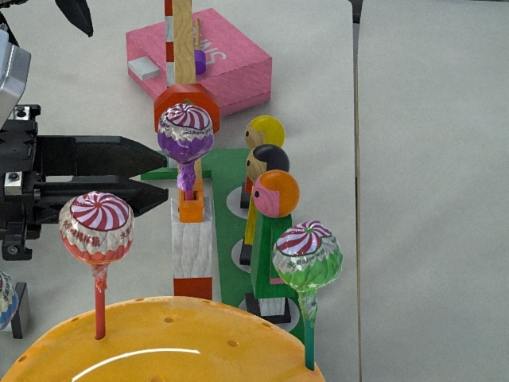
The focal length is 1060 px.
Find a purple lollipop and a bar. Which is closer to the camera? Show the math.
Purple lollipop: pixel (187, 130), depth ~ 48.1 cm
Bar: pixel (180, 25), depth ~ 64.9 cm
Compare the depths: 48.1 < 64.9
Closer to the camera: purple lollipop
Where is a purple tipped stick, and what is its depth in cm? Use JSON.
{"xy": [202, 56], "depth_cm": 91.4}
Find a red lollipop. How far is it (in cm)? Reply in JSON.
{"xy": [106, 220], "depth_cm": 37.9}
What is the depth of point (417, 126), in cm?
94.2
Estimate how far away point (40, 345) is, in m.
0.448
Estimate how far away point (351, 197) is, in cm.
86.3
